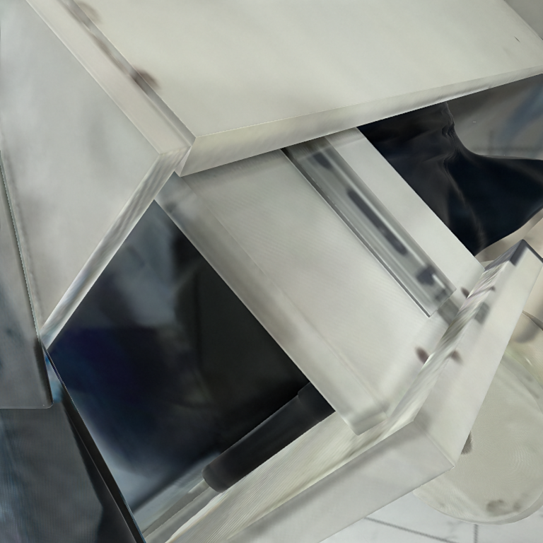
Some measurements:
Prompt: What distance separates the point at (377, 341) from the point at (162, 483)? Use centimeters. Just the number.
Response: 24

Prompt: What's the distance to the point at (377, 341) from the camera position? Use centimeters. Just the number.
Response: 24

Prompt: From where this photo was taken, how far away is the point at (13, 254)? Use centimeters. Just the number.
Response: 21

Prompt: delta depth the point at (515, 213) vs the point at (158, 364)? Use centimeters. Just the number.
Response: 34

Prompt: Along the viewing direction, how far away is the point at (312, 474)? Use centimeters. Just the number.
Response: 23

